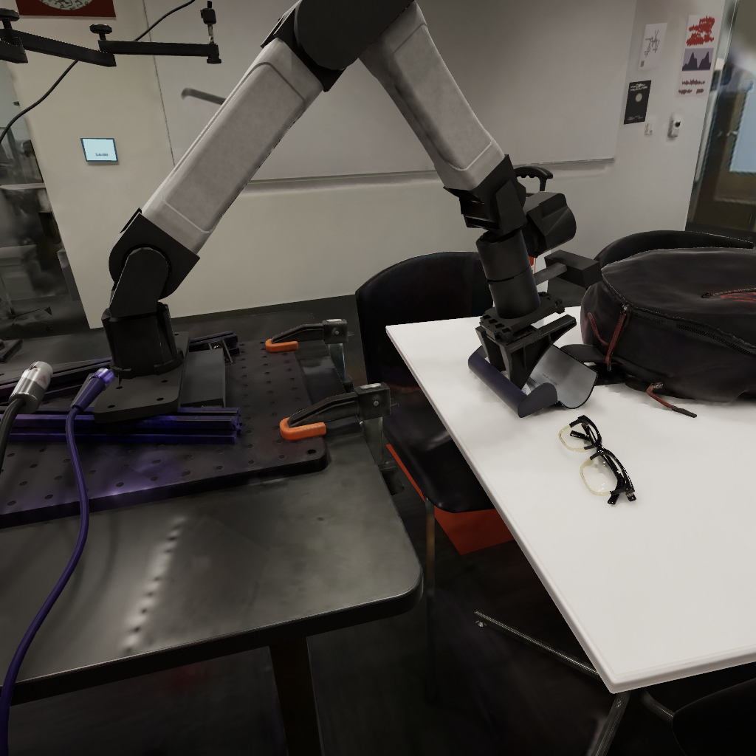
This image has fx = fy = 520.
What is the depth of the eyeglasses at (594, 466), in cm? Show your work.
True size: about 4.0 cm
Opposite edges: (581, 475), (613, 454)
Size in the image = sqrt((613 - 581)^2 + (475 - 454)^2) = 38 px
Depth = focal length * true size / size in the image = 520 * 4.0 / 38 = 54.7 cm
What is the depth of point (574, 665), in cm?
107.6
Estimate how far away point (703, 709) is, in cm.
58.1
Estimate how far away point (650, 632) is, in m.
0.38
